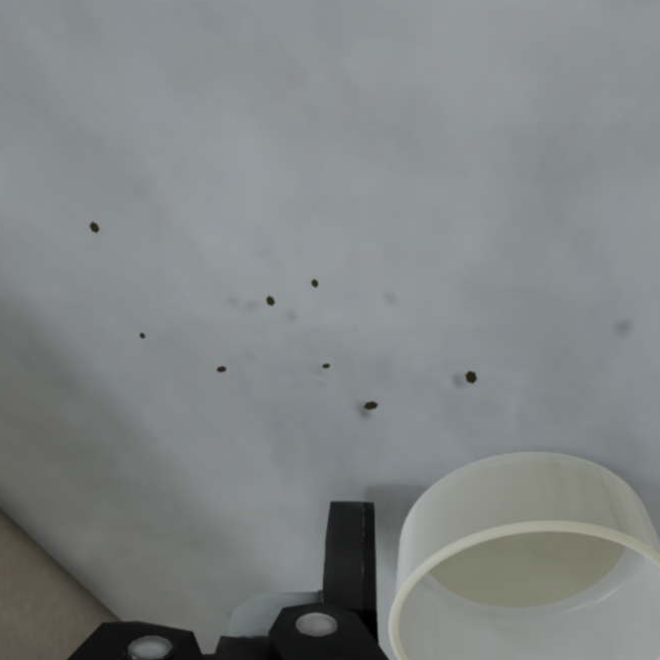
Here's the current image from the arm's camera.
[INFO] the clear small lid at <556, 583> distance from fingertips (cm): 1.8
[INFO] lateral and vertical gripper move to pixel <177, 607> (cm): 5.9 left, then 1.8 down
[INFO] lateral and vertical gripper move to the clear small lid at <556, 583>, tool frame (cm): 0.8 right, then 1.0 down
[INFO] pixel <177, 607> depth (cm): 19.1
